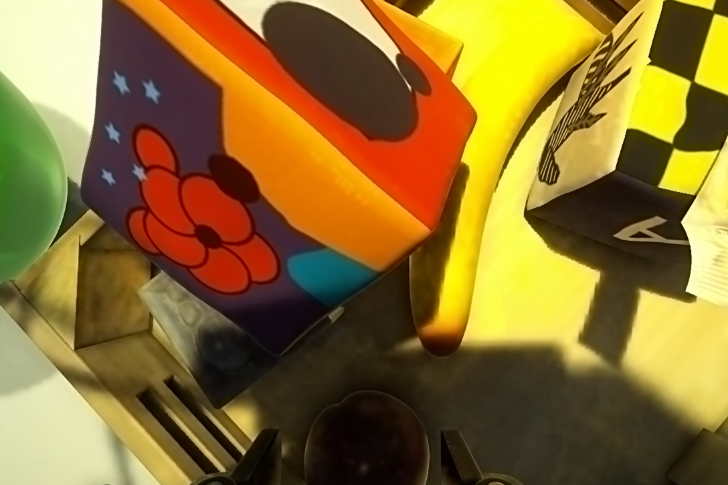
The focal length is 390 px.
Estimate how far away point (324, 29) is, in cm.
9.0
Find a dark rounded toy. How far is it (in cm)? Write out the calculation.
Pixel: (383, 471)
Opposite edges: (305, 450), (426, 480)
Span in the image = √((426 − 305)² + (480 − 450)²) = 125 px
Physical span ≈ 5.0 cm
Depth = focal length × physical span / span in the image = 390 × 5.0 / 125 = 15.6 cm
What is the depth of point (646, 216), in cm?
14.1
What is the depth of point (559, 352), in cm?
19.5
